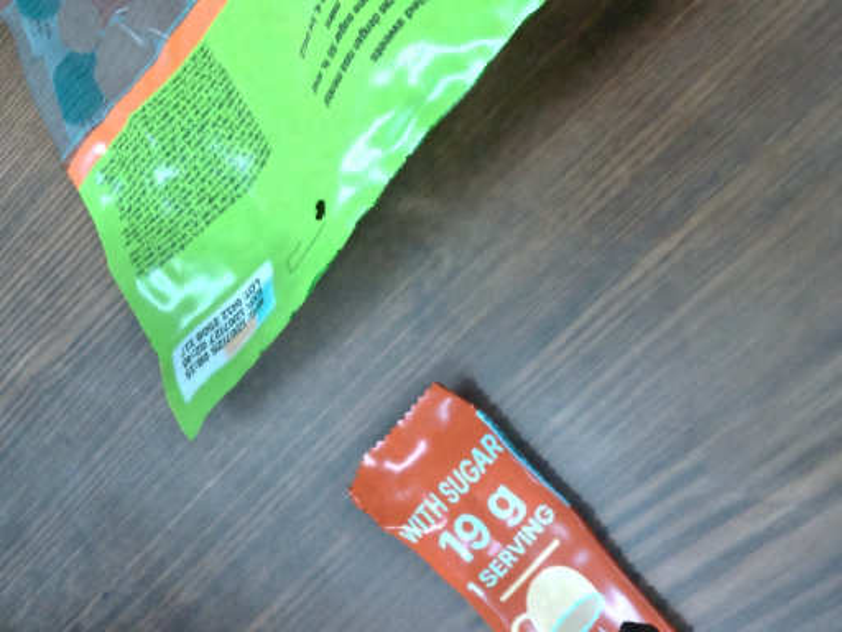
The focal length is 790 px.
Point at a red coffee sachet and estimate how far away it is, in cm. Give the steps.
Position in the image: (443, 455)
Endpoints: (467, 599), (563, 497)
Size in the image = sqrt((563 - 467)**2 + (599 - 497)**2) = 140 px
Physical size ~ 3.2 cm
Distance = focal length * physical size / size in the image = 790 * 3.2 / 140 = 18.1 cm
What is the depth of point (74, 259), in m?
0.23
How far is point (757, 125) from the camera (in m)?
0.16
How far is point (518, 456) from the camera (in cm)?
17.3
